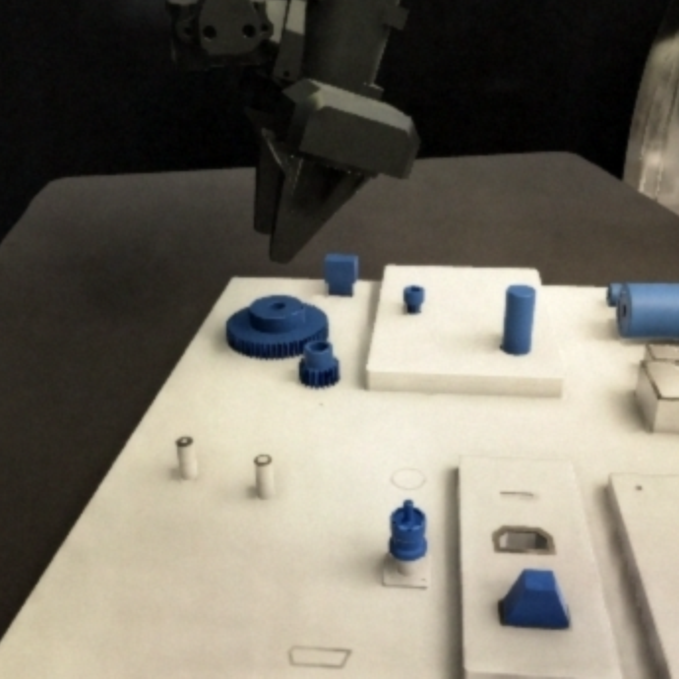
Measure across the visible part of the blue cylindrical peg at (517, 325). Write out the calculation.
Physical size ≈ 3.9 cm
Edge pixels: (515, 355), (522, 285)
Apparent size = √((522 − 515)² + (355 − 285)²) = 70 px
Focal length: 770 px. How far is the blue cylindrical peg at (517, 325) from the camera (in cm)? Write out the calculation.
Depth = focal length × physical size ÷ apparent size = 770 × 3.9 ÷ 70 = 42.9 cm
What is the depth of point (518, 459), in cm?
34.5
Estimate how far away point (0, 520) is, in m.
0.34
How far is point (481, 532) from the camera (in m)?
0.30
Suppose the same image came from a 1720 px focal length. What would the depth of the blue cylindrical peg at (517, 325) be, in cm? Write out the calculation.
Depth = focal length × physical size ÷ apparent size = 1720 × 3.9 ÷ 70 = 95.8 cm
